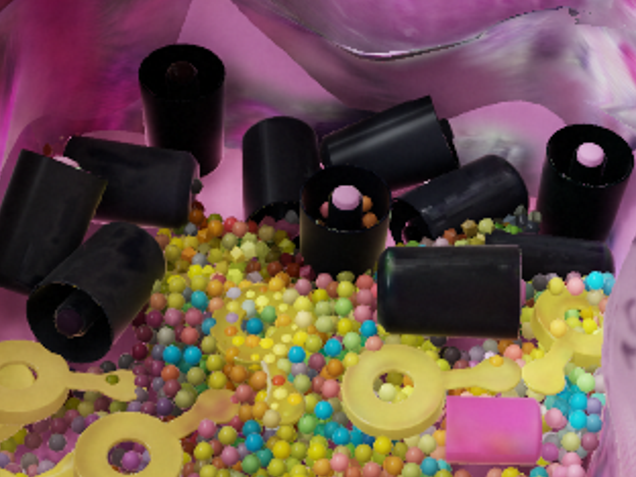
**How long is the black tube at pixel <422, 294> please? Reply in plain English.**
It's about 4.7 cm long.

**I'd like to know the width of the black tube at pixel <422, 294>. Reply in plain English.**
Roughly 3.0 cm.

